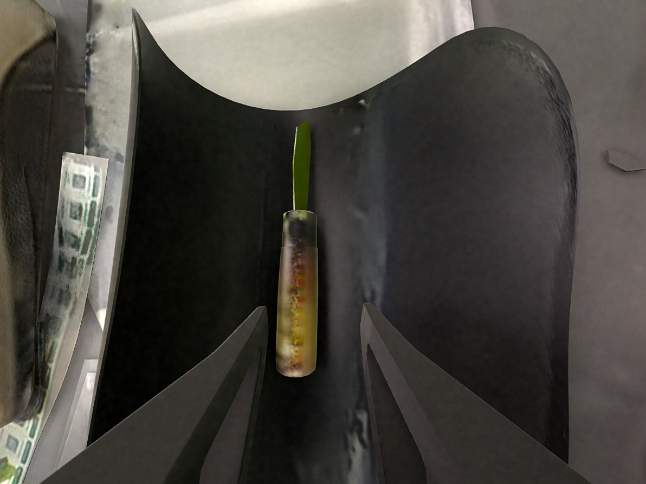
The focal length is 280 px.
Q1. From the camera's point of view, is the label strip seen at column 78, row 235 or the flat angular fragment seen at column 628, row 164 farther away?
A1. The label strip

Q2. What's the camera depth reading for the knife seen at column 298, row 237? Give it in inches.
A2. 6.9 inches

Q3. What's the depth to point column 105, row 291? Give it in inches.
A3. 8.6 inches

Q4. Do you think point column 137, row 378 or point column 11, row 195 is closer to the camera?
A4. Point column 137, row 378

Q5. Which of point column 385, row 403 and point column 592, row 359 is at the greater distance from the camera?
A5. Point column 592, row 359

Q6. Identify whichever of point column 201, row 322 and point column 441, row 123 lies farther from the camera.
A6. Point column 201, row 322

